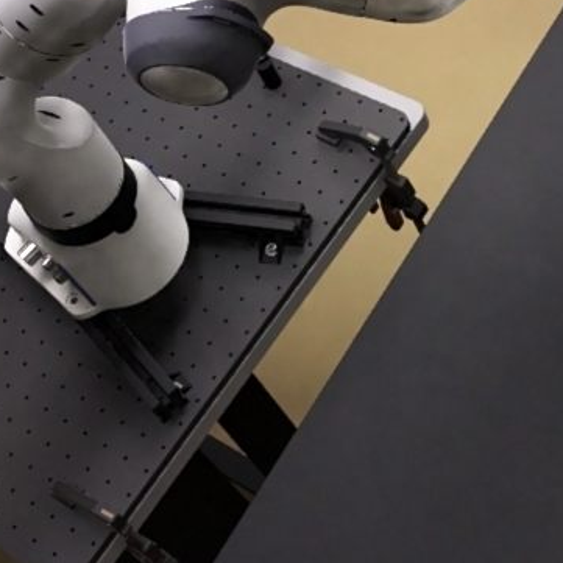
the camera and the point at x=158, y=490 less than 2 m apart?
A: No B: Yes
B

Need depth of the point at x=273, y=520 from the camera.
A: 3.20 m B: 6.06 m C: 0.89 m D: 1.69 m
D

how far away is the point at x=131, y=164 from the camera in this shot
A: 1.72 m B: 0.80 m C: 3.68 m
A

